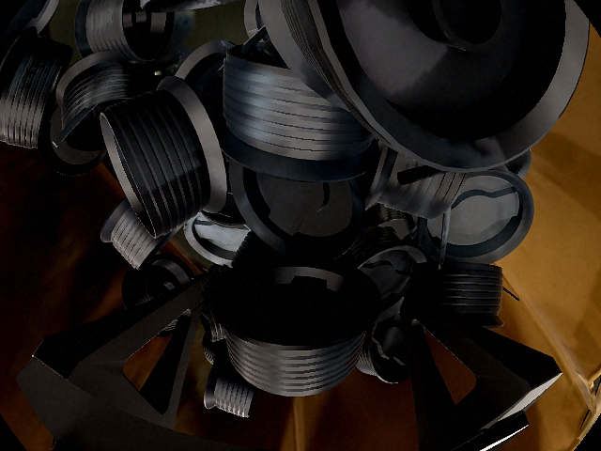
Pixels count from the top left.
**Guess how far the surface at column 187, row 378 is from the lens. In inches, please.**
8.2

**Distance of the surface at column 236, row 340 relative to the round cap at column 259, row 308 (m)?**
0.030

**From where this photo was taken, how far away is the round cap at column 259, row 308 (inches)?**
4.5

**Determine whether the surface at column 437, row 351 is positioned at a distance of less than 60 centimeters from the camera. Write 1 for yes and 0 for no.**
1

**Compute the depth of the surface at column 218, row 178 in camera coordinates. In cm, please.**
9.7

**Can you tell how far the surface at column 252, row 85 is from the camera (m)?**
0.064

